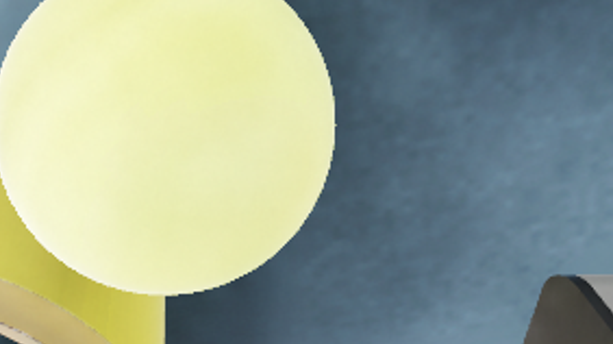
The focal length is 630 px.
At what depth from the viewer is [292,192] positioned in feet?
0.34

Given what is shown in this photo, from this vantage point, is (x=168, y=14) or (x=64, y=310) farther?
(x=64, y=310)

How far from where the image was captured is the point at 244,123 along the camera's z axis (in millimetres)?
93

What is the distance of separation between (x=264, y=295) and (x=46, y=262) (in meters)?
0.08

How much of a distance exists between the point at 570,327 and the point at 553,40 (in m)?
0.10

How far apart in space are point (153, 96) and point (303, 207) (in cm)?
3.5

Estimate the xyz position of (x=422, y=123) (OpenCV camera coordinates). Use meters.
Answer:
(0.029, -0.013, 0.170)

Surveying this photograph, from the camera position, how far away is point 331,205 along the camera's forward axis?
18.0 centimetres

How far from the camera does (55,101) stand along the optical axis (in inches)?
3.50

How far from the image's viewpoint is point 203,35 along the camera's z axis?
0.301 ft

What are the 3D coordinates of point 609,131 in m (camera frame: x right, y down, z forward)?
(0.077, -0.012, 0.183)

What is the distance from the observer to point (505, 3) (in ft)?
0.51

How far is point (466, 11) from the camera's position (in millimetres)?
155

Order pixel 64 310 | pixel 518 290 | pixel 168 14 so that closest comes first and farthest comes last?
pixel 168 14 → pixel 64 310 → pixel 518 290

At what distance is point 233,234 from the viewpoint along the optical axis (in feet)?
0.33

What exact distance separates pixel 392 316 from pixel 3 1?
0.15m

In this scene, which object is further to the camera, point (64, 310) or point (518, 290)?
point (518, 290)
